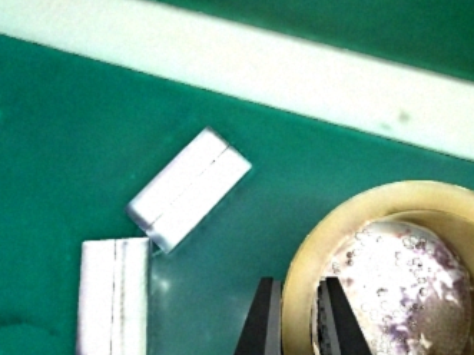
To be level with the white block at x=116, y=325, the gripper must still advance 5.7 centimetres.
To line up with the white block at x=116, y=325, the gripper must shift left.
